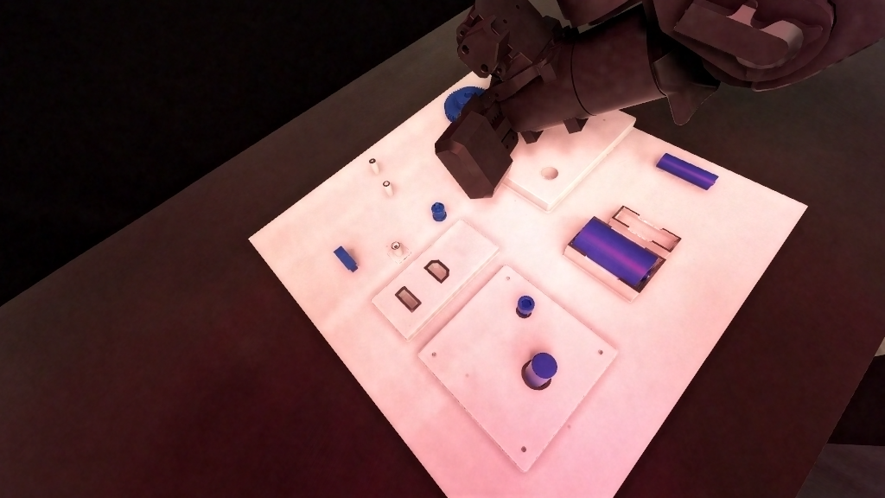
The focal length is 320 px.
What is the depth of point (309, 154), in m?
0.41
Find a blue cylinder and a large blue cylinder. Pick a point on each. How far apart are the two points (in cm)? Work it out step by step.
Blue cylinder: at (667, 161), depth ~ 31.4 cm
Large blue cylinder: at (597, 239), depth ~ 26.4 cm
Difference across the image ~ 12.0 cm
Depth difference = 31.4 - 26.4 = 5.0 cm
Distance = sqrt(difference across the image**2 + depth difference**2) = sqrt(12.0**2 + 5.0**2) = 13.0 cm
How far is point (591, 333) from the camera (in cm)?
25.2
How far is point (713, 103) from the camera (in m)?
0.37
